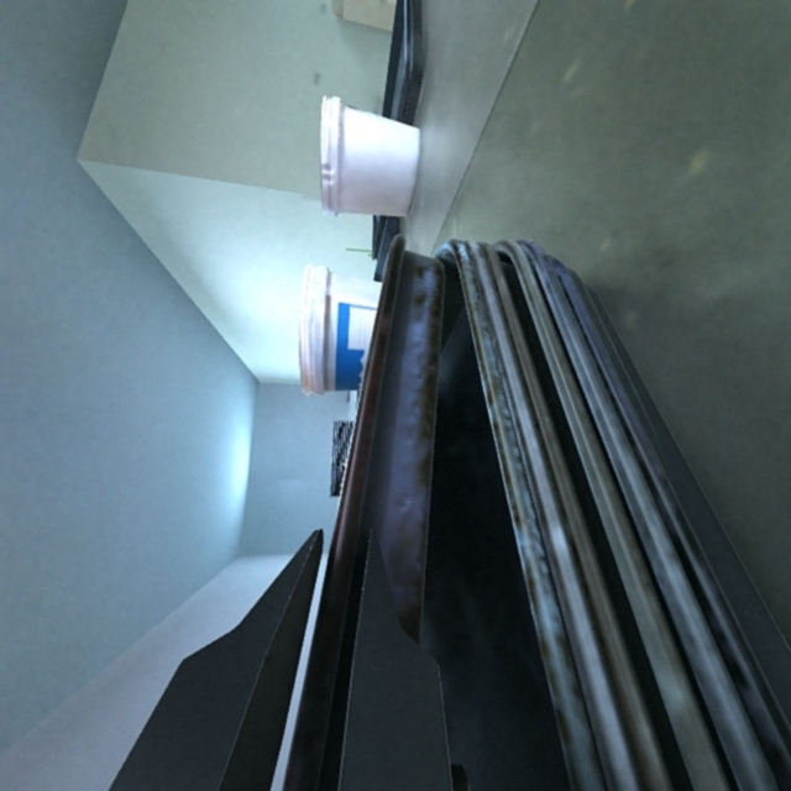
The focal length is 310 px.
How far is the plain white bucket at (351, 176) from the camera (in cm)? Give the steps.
Physical size ≈ 19.3 cm
Opposite edges: (320, 155), (420, 159)
Size in pixels = √((420 − 320)² + (159 − 155)²) = 100 px
Depth = focal length × physical size / size in pixels = 310 × 19.3 / 100 = 59.8 cm
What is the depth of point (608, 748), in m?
0.065
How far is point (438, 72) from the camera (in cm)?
51.0
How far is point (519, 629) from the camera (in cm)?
12.7
